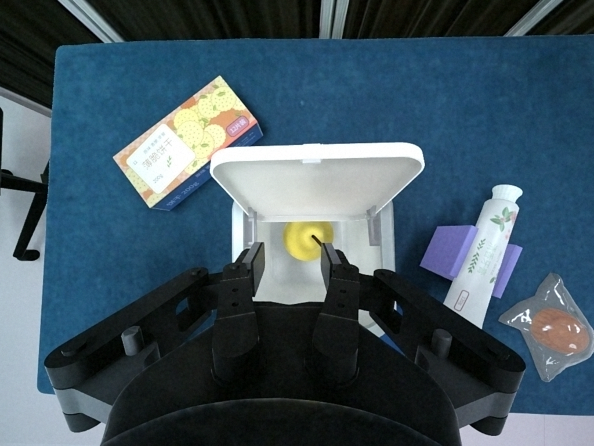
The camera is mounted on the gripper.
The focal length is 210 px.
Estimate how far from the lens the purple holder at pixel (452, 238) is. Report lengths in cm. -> 29.9cm
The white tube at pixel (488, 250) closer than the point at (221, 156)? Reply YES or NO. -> NO
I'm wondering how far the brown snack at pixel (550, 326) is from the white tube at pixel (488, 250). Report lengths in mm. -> 181mm
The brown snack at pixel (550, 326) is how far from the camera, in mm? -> 313mm
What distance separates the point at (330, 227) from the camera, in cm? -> 29.0cm
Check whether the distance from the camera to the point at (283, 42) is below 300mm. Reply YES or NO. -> NO
